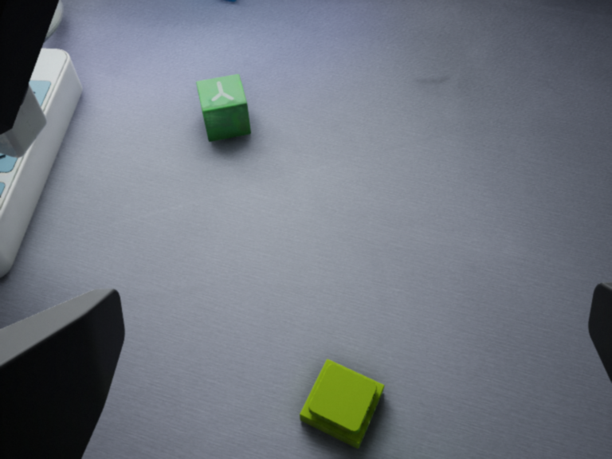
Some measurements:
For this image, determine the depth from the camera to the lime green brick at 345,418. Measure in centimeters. 27.7 cm
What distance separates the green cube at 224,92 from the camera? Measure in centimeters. 38.0 cm
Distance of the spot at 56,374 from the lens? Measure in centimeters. 8.4 cm
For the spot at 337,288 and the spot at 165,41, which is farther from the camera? the spot at 165,41
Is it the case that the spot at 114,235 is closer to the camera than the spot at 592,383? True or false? false
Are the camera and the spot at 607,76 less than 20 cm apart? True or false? false
